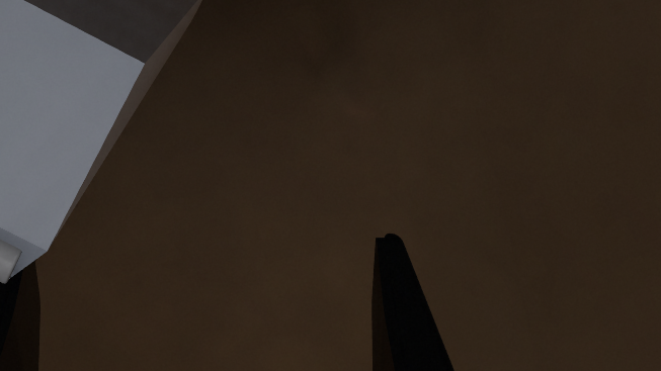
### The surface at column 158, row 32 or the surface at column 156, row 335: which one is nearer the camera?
the surface at column 158, row 32

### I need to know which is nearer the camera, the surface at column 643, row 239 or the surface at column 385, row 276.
the surface at column 385, row 276

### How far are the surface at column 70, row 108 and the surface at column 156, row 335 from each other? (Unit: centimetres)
65.2 centimetres

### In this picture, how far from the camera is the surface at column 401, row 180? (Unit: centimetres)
73.0 centimetres

